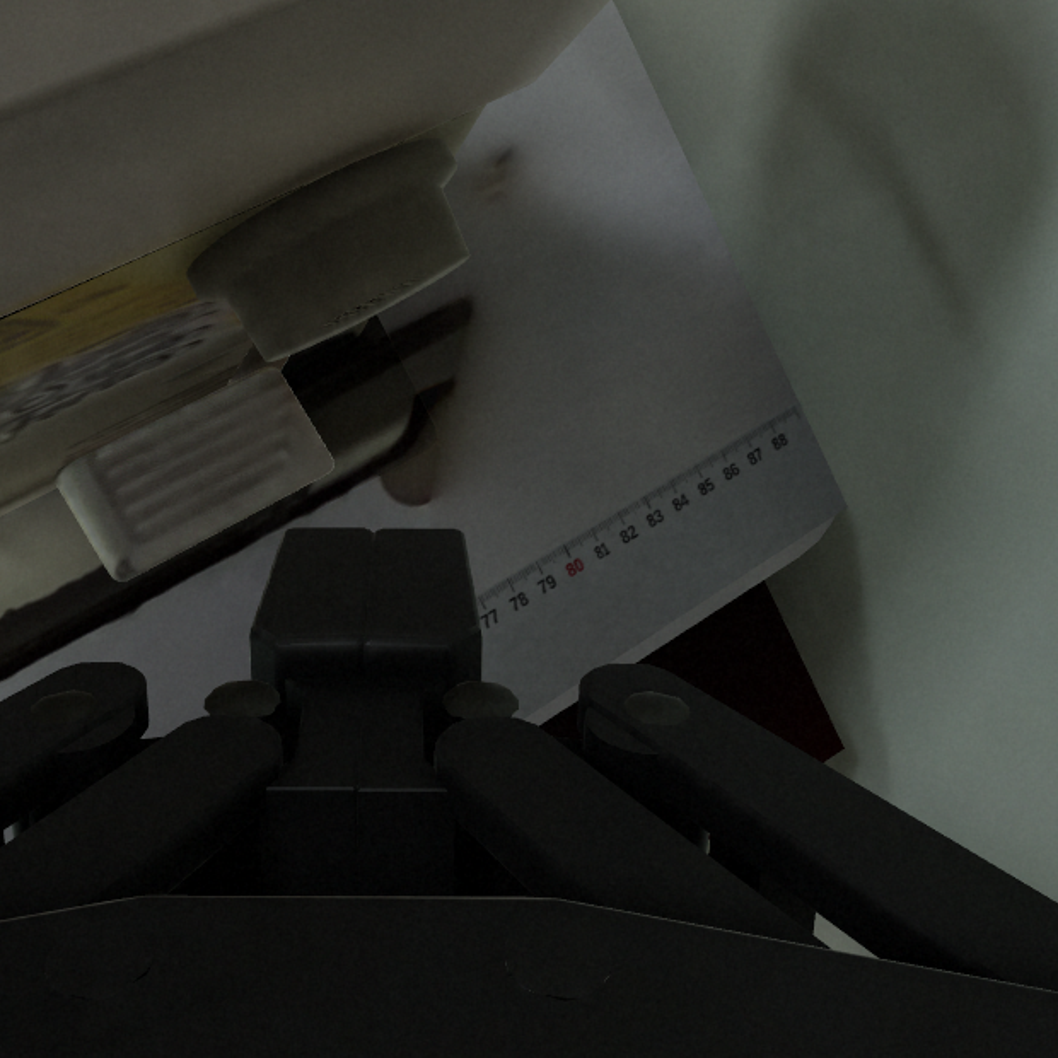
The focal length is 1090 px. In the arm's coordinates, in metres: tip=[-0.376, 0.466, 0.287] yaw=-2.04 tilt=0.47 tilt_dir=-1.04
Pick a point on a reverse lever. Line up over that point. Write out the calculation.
Reverse lever: pixel (219, 454)
Where the gripper would land: (199, 559)
Error right in the picture: about -0.002 m
Error up in the picture: about 0.022 m
Picture right, in the arm's axes = (cos(yaw), sin(yaw)) = (cos(-2.04), sin(-2.04)) = (-0.452, -0.892)
Picture up, in the arm's axes = (-sin(yaw), cos(yaw)) = (0.892, -0.452)
Move = error right * picture right + error up * picture up = -0.002 * (-0.452, -0.892) + 0.022 * (0.892, -0.452) = (0.021, -0.008) m
Goal = tip + move = (-0.376, 0.466) + (0.021, -0.008) = (-0.355, 0.458) m
Length of the move = sqrt(0.021^2 + (-0.008)^2) = 0.022 m
Already lined up (within 0.02 m)? 0.022 >= 0.02, so no
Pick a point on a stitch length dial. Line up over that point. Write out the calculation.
Stitch length dial: pixel (311, 253)
Where the gripper would land: (199, 559)
Error right in the picture: about 0.004 m
Error up in the picture: about 0.047 m
Picture right, in the arm's axes = (cos(yaw), sin(yaw)) = (cos(-2.04), sin(-2.04)) = (-0.452, -0.892)
Picture up, in the arm's axes = (-sin(yaw), cos(yaw)) = (0.892, -0.452)
Move = error right * picture right + error up * picture up = 0.004 * (-0.452, -0.892) + 0.047 * (0.892, -0.452) = (0.040, -0.025) m
Goal = tip + move = (-0.376, 0.466) + (0.040, -0.025) = (-0.336, 0.441) m
Length of the move = sqrt(0.040^2 + (-0.025)^2) = 0.047 m
Already lined up (within 0.02 m)? 0.047 >= 0.02, so no
